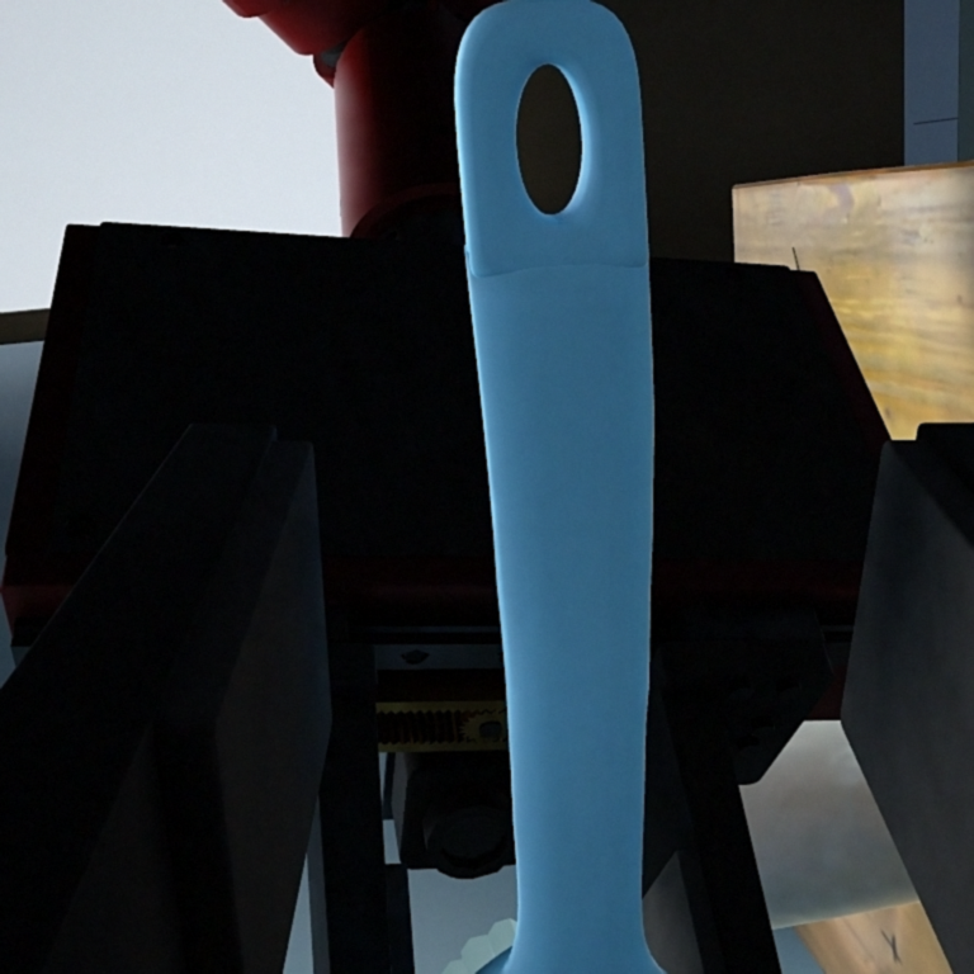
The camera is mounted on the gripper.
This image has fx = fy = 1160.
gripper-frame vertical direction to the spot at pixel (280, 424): down
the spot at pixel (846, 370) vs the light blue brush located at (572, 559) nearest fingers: the light blue brush located at (572, 559)
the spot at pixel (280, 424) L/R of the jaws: left
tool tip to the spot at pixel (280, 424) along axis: 94 mm
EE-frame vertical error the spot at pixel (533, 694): 17 mm down
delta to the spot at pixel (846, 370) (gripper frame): 61 mm right, 27 mm down and 129 mm forward
